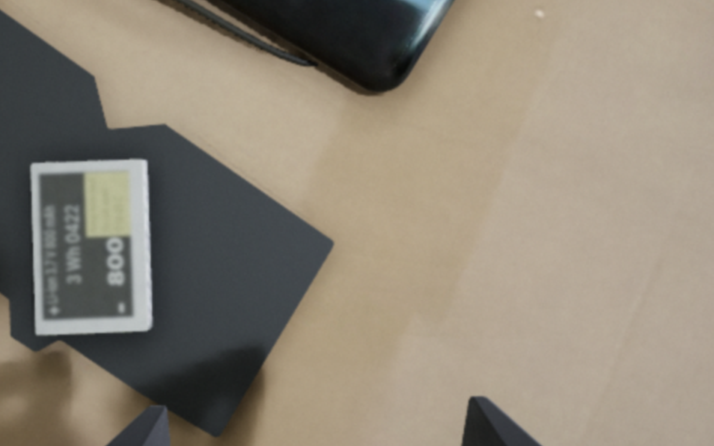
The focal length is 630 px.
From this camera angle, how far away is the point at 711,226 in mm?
202

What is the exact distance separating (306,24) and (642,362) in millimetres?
146

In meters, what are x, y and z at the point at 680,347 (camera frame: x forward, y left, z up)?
(0.203, -0.100, -0.038)

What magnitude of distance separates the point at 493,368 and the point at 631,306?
47 millimetres

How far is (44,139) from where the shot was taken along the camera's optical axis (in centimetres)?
18.6

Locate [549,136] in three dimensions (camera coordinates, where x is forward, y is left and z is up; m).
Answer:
(0.198, -0.059, 0.027)

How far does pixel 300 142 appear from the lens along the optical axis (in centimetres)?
19.3

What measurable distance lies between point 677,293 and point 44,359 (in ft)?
0.642

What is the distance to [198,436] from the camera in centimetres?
19.5

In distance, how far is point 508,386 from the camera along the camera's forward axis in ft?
0.657

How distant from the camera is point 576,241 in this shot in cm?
20.0

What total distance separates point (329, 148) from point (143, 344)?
0.268 ft

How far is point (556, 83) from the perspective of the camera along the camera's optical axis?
0.647ft

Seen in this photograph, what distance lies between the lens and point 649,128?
20.0 centimetres

